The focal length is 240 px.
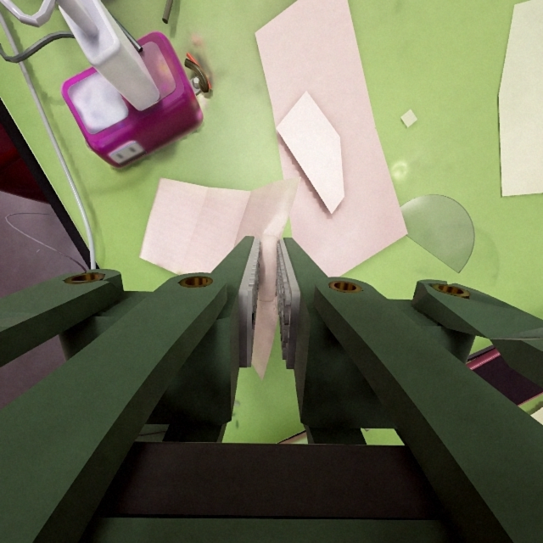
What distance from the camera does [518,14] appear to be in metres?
0.22

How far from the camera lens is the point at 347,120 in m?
0.23

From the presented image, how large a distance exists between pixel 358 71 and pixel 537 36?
166 mm

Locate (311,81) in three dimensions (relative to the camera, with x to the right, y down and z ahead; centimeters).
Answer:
(3.7, -17.6, 22.4)

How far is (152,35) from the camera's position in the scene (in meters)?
0.19

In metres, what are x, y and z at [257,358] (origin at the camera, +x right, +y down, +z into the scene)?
(-0.008, 0.049, 0.136)

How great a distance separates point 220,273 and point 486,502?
57 millimetres

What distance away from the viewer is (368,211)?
24.0 cm

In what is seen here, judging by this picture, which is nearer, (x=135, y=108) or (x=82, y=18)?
(x=82, y=18)

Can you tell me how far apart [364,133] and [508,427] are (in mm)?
268

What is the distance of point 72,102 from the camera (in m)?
0.20

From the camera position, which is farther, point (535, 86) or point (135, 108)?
point (535, 86)

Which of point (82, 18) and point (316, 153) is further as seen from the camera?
point (316, 153)

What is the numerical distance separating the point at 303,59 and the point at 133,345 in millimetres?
284

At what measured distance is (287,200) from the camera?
12.8 cm

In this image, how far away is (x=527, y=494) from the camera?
14mm

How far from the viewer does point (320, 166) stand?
0.22 meters

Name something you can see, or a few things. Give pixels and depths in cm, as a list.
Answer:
- magenta power strip (159, 122): 20.5 cm
- translucent semicircular sheet (444, 215): 24.3 cm
- black cord (64, 34): 18.8 cm
